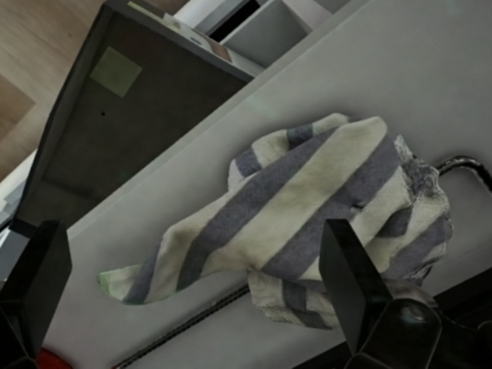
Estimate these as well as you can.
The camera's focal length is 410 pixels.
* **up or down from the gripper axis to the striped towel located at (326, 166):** Down.
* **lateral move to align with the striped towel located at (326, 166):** Right by 88 mm.
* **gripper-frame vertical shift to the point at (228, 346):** Down by 318 mm.
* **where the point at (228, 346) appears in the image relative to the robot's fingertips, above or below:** Below.
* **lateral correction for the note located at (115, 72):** Left.
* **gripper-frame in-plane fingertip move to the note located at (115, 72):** Left by 106 mm, down by 44 mm.
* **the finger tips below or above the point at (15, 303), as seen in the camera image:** Above.
